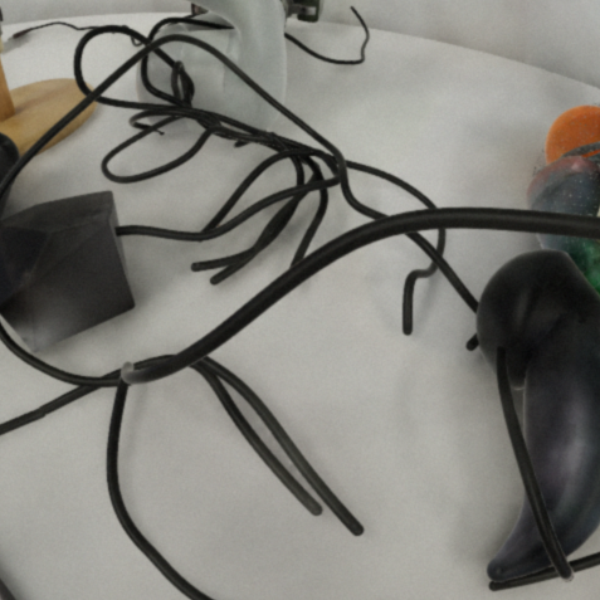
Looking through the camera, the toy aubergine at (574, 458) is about 11.0 cm away.
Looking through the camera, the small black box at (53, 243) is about 14.7 cm away.
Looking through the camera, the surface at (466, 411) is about 15.6 cm away.
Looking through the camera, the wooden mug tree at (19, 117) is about 30.3 cm away.
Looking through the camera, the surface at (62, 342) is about 17.6 cm away.
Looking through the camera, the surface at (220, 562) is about 12.2 cm away.
